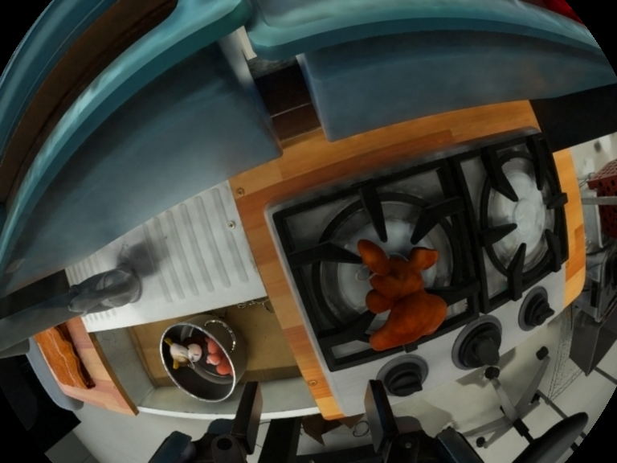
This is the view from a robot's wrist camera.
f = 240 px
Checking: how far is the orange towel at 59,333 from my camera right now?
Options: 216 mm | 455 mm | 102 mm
216 mm
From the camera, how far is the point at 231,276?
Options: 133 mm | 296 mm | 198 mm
198 mm
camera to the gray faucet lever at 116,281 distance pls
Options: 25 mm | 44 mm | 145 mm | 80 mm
145 mm
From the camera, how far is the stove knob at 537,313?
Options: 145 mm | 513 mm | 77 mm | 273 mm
145 mm
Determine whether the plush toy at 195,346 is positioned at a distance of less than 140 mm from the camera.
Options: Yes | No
No
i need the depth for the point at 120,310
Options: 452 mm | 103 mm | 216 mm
216 mm
